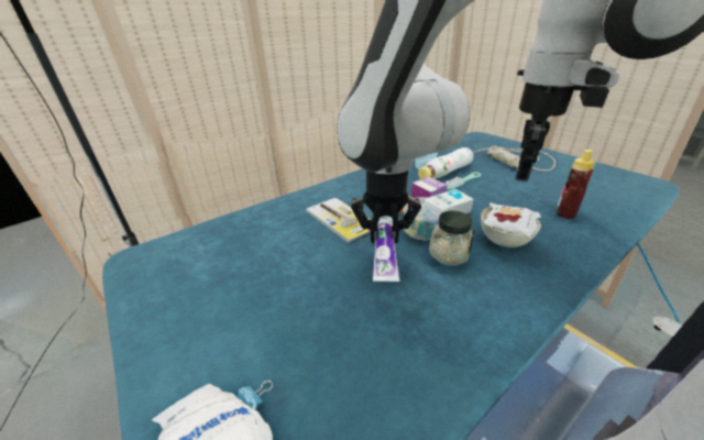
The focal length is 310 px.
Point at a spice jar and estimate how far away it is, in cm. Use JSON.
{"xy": [447, 249], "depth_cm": 60.0}
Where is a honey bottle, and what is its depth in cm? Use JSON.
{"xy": [572, 208], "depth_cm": 75.0}
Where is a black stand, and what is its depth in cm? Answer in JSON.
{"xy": [86, 145], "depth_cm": 83.9}
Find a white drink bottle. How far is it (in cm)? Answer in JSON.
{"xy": [447, 166], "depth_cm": 95.5}
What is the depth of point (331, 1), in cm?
114.5
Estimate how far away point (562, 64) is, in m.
0.475
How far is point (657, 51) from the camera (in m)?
0.373
